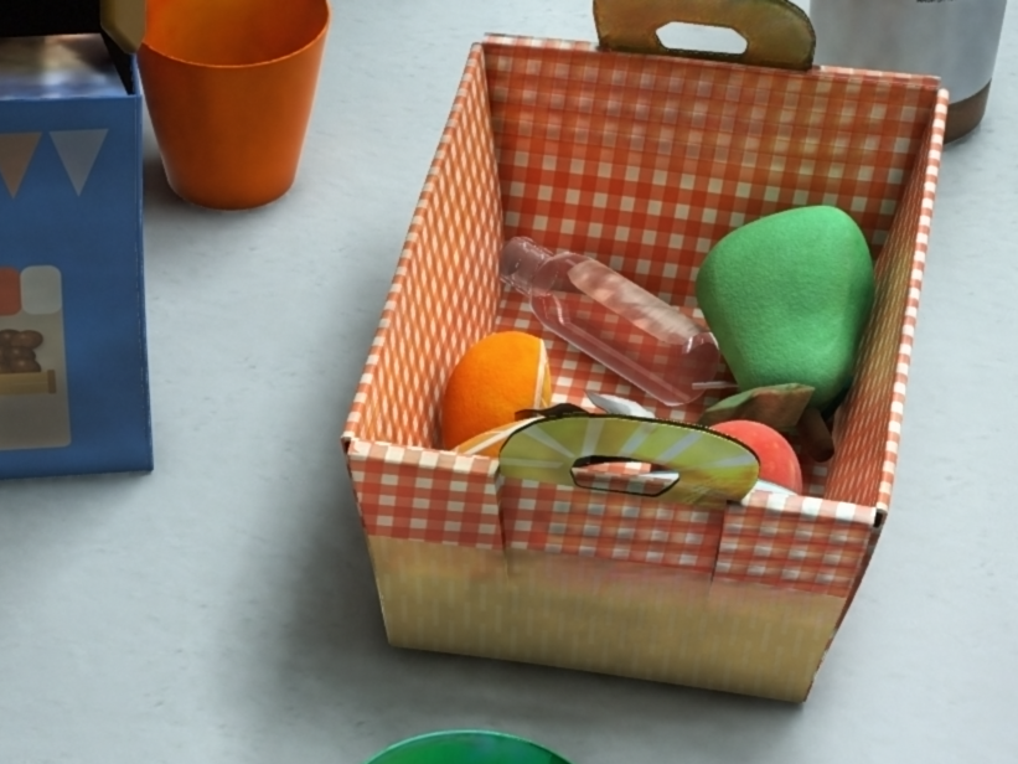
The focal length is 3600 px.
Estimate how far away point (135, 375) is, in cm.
127.2
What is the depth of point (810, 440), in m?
1.286
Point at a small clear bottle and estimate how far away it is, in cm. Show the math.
Position in the image: (599, 304)
Edges: (594, 357), (639, 286)
Span in pixels = sqrt((639 - 594)^2 + (357 - 286)^2) = 84 px
Physical span: about 3.1 cm
Distance from the camera = focal length * physical span / span in pixels = 3600 * 3.1 / 84 = 132.9 cm
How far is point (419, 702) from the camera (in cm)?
120.5
